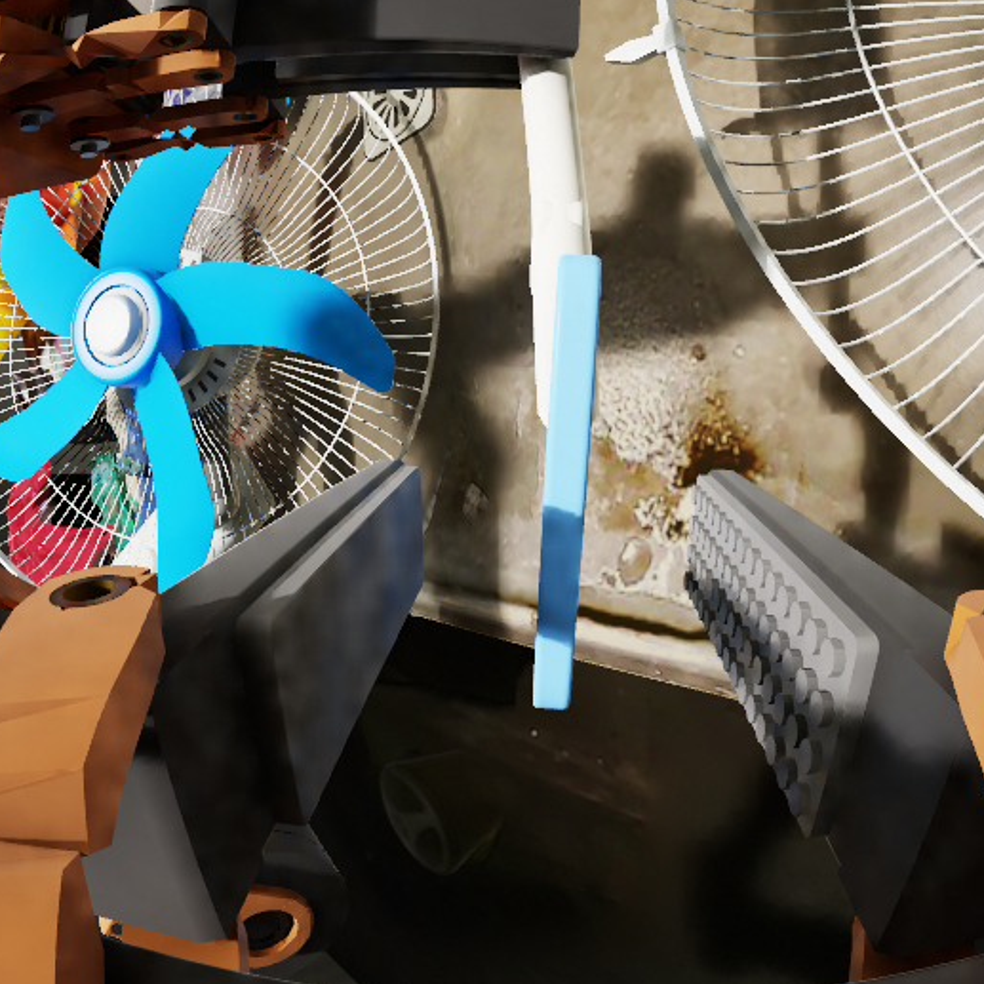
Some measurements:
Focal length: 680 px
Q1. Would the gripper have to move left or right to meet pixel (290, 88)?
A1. left

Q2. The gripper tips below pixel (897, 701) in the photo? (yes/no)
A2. No.

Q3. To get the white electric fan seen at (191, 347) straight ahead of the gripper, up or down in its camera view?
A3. up

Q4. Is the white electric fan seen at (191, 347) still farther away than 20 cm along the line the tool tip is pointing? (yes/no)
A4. Yes.

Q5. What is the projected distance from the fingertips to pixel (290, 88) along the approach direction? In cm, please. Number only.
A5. 3.8

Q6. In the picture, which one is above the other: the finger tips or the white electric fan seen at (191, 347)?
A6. The white electric fan seen at (191, 347).

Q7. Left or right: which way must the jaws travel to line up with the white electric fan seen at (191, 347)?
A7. left

